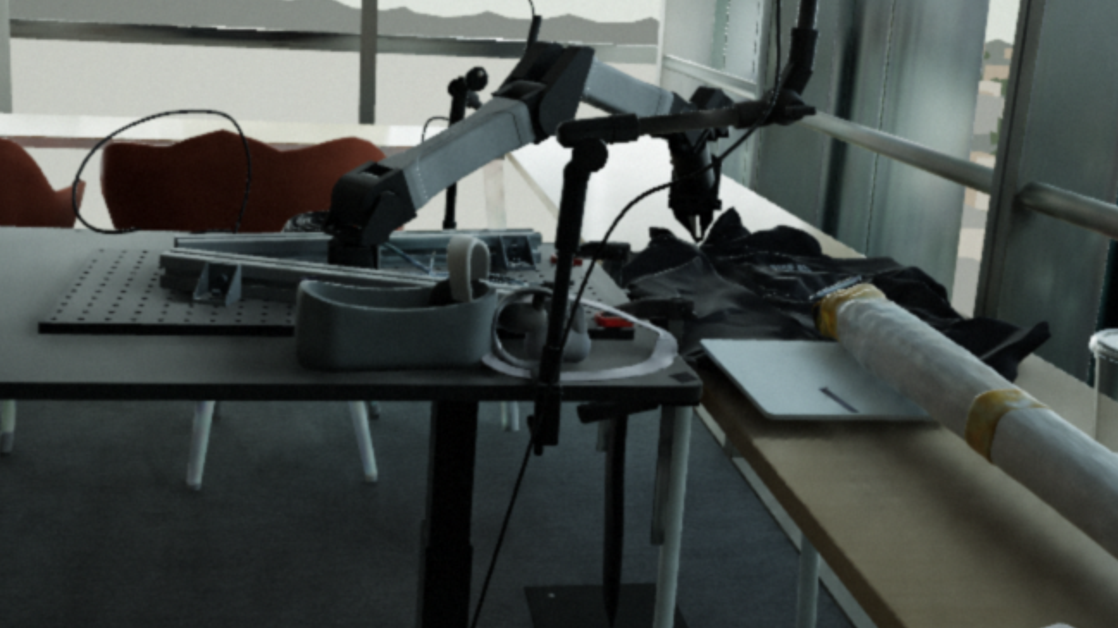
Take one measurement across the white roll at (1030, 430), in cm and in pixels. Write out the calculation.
Actual size ≈ 7.0 cm
Opposite edges: (1001, 469), (1049, 407)
Apparent size = √((1049 - 1001)² + (469 - 407)²) = 78 px
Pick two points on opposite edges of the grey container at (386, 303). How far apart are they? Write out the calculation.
Actual size ≈ 18.8 cm
Opposite edges: (296, 300), (495, 307)
Apparent size = √((495 - 296)² + (307 - 300)²) = 199 px
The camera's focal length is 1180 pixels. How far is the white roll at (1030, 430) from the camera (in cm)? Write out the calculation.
Depth = focal length × actual size / apparent size = 1180 × 7.0 / 78 = 105.9 cm
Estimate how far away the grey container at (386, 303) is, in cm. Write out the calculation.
Depth = focal length × actual size / apparent size = 1180 × 18.8 / 199 = 111.5 cm
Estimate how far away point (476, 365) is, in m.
1.144
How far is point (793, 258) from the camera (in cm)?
175.0
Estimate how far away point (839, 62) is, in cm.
267.1
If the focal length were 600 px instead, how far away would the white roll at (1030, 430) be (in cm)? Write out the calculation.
Depth = focal length × actual size / apparent size = 600 × 7.0 / 78 = 53.8 cm
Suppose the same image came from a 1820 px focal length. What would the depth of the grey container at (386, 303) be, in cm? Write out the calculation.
Depth = focal length × actual size / apparent size = 1820 × 18.8 / 199 = 171.9 cm
